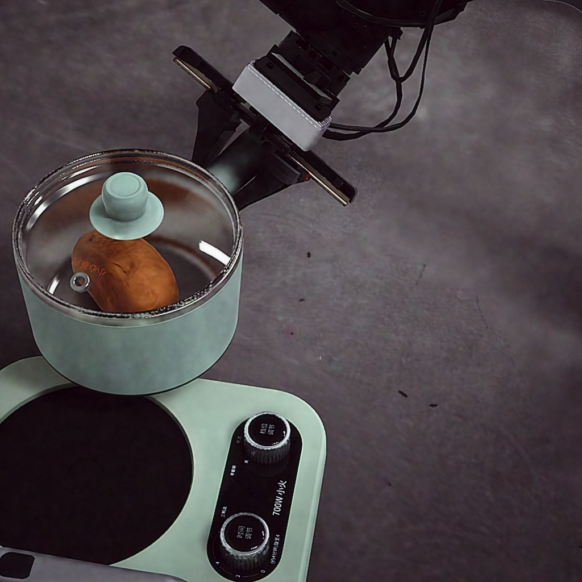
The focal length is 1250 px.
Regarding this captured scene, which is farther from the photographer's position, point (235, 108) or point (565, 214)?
point (565, 214)

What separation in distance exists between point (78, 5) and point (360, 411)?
585 millimetres

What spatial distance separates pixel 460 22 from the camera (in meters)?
1.32

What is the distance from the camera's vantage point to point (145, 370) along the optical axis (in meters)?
0.86

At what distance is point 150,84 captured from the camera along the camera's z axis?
1.25m

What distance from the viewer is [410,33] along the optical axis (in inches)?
51.49

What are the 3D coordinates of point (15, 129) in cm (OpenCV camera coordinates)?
(-26.3, -15.4, 119.8)

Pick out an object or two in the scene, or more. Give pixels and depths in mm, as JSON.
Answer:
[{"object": "lid", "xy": [170, 245], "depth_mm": 835}, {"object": "green small steamer pot", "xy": [192, 326], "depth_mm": 842}]

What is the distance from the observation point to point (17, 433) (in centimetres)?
91.3

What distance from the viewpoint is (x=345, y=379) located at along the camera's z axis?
1017mm

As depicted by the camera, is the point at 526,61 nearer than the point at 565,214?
No

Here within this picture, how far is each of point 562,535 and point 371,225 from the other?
337mm

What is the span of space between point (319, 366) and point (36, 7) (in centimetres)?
55.0

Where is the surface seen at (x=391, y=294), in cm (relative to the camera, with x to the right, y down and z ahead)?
(8.6, 0.3, 107.7)

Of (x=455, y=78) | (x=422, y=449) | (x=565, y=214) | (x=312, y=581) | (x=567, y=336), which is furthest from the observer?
(x=455, y=78)

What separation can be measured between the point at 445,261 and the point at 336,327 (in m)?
0.12

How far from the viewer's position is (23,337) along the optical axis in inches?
40.79

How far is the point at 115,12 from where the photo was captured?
131.8 cm
